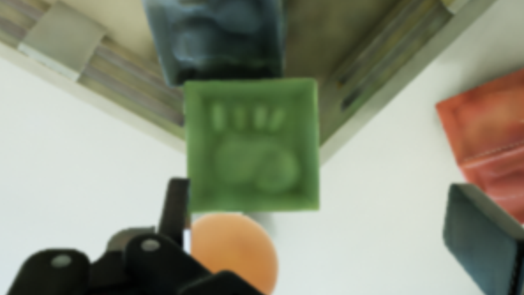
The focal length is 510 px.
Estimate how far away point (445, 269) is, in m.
0.38
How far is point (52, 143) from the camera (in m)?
0.34
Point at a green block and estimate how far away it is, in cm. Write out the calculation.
Pixel: (265, 122)
Endpoints: (185, 147), (319, 144)
Apparent size = √((319 - 185)² + (147 - 144)²) = 134 px
True size ≈ 5.3 cm
Depth = focal length × true size / apparent size = 510 × 5.3 / 134 = 20.2 cm
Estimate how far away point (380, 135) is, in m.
0.31
